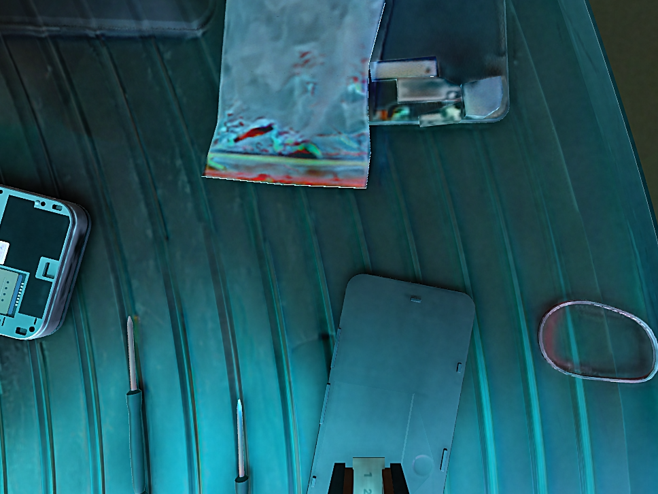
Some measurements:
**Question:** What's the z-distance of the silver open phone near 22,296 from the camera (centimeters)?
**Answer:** In camera coordinates, the silver open phone near 22,296 has a depth of 15.5 centimeters.

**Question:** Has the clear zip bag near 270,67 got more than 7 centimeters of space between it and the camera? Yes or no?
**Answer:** yes

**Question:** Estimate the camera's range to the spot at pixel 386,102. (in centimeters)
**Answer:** In this image, the depth of the spot at pixel 386,102 is roughly 14.9 centimeters.

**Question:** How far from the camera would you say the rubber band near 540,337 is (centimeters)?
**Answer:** From the lens, the rubber band near 540,337 is about 14.0 centimeters away.

